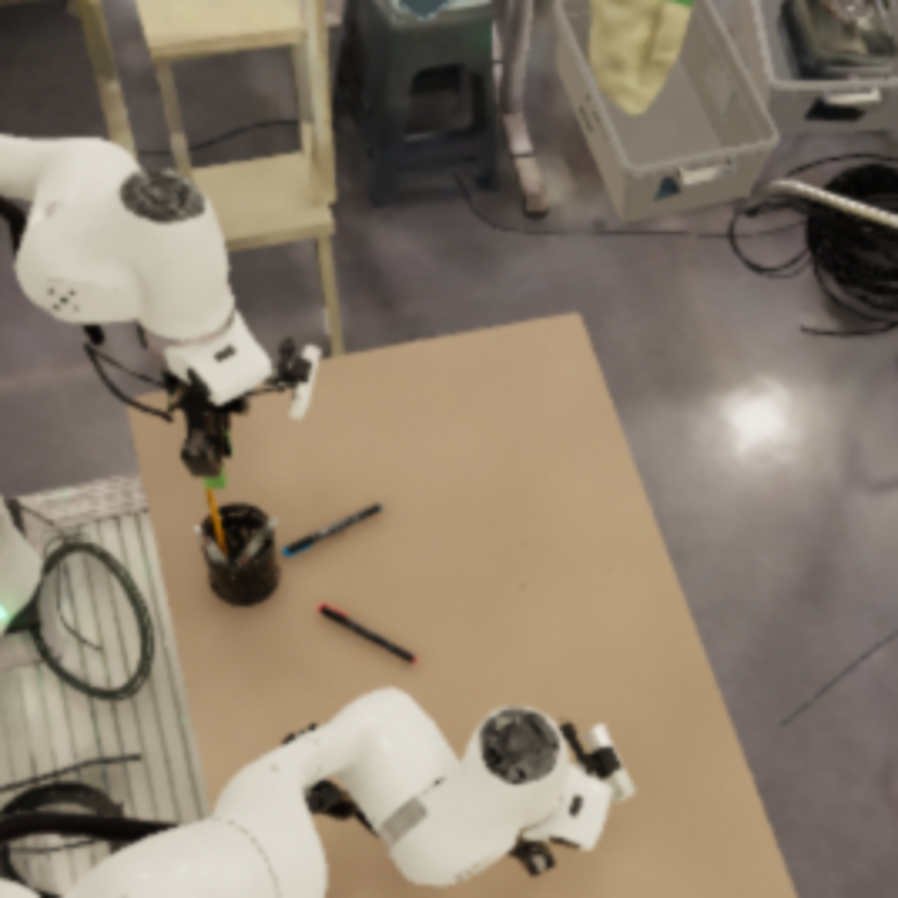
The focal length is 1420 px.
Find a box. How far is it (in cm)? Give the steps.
Location: (631, 112)
Edge pixels: (579, 121), (739, 54)
Size in pixels = sqrt((739 - 579)**2 + (121 - 54)**2) = 173 px
Actual size ~ 37.3 cm
Distance from the camera = focal length * actual size / size in pixels = 1420 * 37.3 / 173 = 306.2 cm
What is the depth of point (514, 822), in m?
1.219
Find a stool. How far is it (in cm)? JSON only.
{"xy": [403, 68], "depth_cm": 279.1}
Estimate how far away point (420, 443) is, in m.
1.777
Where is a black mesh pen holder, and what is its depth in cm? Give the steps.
Location: (252, 591)
Edge pixels: (231, 503), (249, 606)
Size in pixels = sqrt((249 - 231)**2 + (606 - 503)**2) = 105 px
Actual size ~ 12.1 cm
Distance from the camera = focal length * actual size / size in pixels = 1420 * 12.1 / 105 = 163.6 cm
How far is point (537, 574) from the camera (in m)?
1.713
